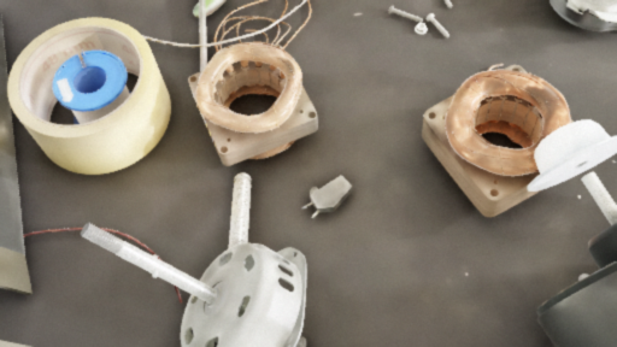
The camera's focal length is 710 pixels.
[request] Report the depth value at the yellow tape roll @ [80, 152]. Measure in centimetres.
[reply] Approximately 46.2cm
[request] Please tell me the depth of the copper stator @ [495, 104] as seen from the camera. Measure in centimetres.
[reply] Approximately 46.0cm
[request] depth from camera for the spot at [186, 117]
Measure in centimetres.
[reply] Approximately 50.9cm
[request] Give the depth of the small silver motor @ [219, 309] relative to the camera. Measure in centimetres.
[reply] Approximately 38.0cm
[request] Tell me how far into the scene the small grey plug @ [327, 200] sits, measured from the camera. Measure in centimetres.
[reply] Approximately 46.2cm
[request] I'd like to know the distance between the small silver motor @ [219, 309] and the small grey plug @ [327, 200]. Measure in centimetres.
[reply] Approximately 11.5cm
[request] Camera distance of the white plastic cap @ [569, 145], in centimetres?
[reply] Approximately 38.4cm
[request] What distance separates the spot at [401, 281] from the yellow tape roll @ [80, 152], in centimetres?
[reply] Approximately 22.3cm
